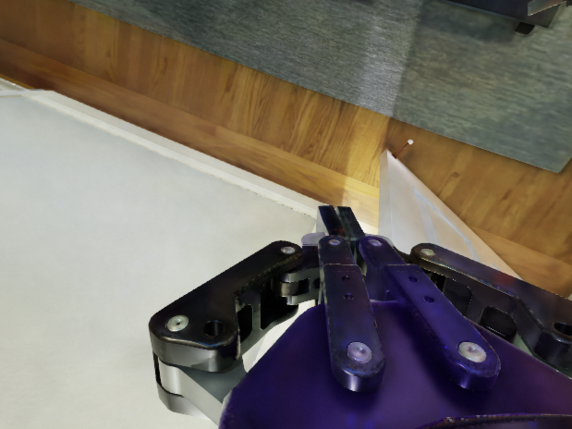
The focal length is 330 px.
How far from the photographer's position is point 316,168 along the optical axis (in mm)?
1266

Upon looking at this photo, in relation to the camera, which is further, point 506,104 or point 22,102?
point 22,102

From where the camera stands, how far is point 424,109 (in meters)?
1.082

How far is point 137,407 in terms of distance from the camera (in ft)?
1.585

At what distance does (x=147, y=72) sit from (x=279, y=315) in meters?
1.430

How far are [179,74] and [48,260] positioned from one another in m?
0.876

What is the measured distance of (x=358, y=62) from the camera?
108.0 cm

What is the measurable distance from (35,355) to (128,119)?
1.131m

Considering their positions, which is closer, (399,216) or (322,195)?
(399,216)

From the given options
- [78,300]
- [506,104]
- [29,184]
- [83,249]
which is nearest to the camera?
[78,300]

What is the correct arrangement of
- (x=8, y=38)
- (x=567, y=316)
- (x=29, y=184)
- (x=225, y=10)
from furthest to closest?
(x=8, y=38), (x=225, y=10), (x=29, y=184), (x=567, y=316)

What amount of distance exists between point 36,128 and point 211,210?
0.704 meters

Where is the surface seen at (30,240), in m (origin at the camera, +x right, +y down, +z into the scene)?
(-0.541, 0.055, 0.694)

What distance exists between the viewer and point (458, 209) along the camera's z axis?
1.183 meters

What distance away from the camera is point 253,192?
121.9cm

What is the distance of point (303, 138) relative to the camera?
123.3 centimetres

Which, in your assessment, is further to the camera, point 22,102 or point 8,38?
point 8,38

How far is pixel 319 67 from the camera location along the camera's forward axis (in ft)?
3.668

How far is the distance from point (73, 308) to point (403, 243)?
0.591 meters

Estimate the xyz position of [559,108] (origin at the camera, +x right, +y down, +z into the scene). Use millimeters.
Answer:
(833, -322, 984)

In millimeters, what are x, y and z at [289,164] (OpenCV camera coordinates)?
(15, -200, 1287)

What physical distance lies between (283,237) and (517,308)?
36.33 inches

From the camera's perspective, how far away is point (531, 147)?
1043mm
